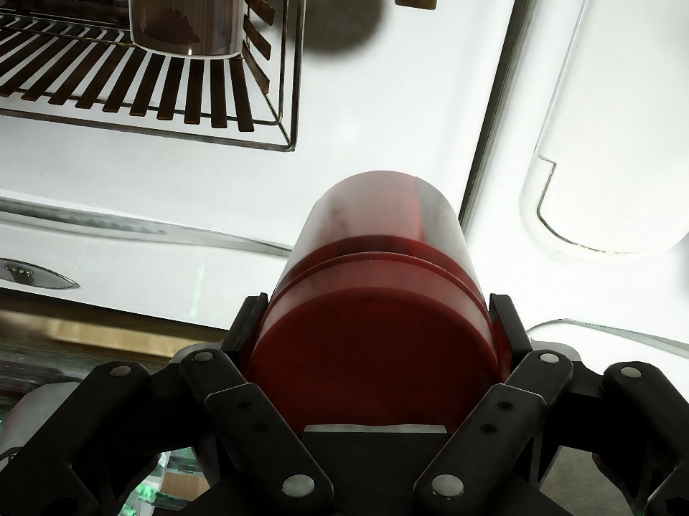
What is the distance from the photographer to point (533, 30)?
1.236ft

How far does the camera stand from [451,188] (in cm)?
42.3

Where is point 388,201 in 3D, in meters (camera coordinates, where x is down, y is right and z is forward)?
(-0.019, 0.015, 0.210)

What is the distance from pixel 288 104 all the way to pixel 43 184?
189 mm

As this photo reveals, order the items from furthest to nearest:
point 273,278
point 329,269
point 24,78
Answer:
1. point 273,278
2. point 24,78
3. point 329,269

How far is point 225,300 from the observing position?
0.528 meters

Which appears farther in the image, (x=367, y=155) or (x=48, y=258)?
(x=48, y=258)

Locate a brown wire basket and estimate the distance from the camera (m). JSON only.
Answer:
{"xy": [72, 82], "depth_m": 0.348}

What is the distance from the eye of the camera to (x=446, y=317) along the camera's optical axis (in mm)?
144

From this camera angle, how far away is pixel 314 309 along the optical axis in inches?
5.74

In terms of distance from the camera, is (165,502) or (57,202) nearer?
(57,202)

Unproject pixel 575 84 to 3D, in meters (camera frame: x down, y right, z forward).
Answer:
(-0.109, 0.146, 0.376)

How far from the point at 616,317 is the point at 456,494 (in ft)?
1.283

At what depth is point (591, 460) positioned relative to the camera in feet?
5.227

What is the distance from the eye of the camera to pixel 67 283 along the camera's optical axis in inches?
21.50

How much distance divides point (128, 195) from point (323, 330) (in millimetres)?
341

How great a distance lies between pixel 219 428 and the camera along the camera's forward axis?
0.123 metres

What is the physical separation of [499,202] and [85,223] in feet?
1.102
